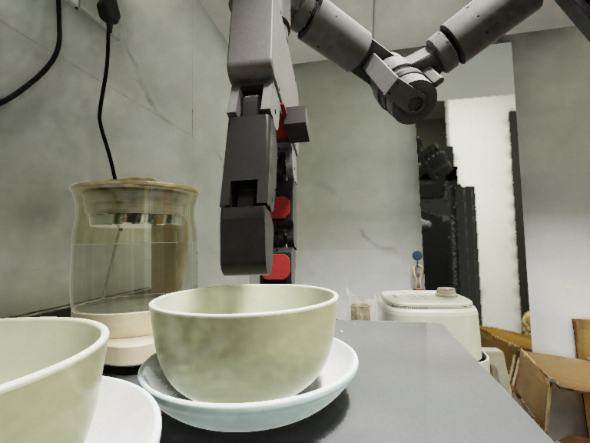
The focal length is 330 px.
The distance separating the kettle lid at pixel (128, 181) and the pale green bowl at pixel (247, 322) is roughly 23.8 centimeters.
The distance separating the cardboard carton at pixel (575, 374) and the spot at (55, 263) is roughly 108.5 centimeters.
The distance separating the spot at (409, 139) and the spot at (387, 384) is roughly 91.9 centimeters.
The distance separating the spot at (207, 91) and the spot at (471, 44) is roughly 62.1 centimeters.
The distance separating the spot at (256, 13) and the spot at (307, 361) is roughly 32.5 centimeters.
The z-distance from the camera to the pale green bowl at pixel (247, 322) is 20.3 centimeters.
